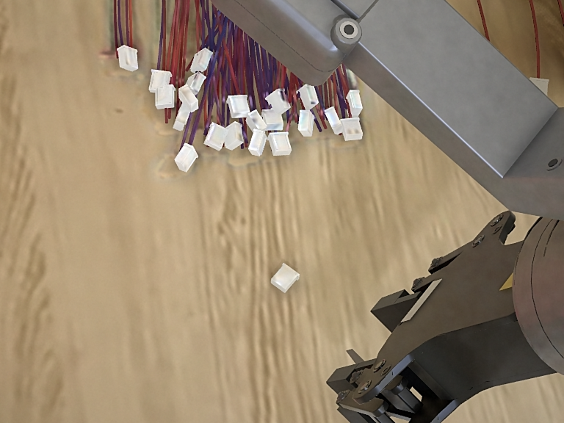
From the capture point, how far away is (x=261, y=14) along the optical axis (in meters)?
0.556

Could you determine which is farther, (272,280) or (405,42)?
(272,280)

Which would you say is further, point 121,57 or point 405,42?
point 121,57

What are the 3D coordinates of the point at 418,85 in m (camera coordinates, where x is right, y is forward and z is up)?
(0.038, 0.551, 0.035)

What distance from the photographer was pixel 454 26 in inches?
22.04

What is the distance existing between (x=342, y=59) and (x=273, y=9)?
0.97 inches

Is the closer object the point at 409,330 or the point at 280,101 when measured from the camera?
the point at 409,330

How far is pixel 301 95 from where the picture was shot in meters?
0.838

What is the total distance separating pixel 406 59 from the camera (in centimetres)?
55.2

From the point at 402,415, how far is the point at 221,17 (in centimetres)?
23.7

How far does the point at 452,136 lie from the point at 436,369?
0.401 feet

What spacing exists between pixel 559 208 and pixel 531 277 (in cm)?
4.3

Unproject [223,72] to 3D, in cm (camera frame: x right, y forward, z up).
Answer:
(-2.5, 84.3, 5.9)

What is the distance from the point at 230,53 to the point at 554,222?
29.0 cm

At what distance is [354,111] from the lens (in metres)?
0.835

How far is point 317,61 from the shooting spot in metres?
0.556

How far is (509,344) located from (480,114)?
92mm

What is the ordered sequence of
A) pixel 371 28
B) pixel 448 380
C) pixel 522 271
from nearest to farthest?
1. pixel 371 28
2. pixel 522 271
3. pixel 448 380

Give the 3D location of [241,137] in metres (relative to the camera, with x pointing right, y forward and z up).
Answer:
(-0.017, 0.825, 0.031)

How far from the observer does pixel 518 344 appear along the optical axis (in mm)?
611

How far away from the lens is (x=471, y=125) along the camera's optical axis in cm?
55.4

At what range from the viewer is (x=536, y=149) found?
553 mm

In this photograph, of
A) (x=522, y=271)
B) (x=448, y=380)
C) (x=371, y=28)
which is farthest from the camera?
(x=448, y=380)
